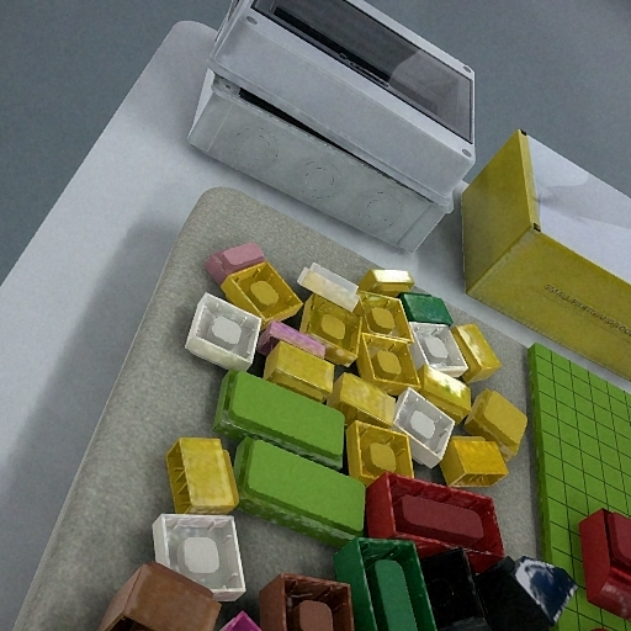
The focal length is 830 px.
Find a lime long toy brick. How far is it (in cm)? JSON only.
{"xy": [316, 513], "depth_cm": 36.4}
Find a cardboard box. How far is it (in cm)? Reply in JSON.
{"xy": [537, 244], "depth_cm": 61.5}
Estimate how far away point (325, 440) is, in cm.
39.4
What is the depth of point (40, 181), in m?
1.570
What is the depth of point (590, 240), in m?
0.642
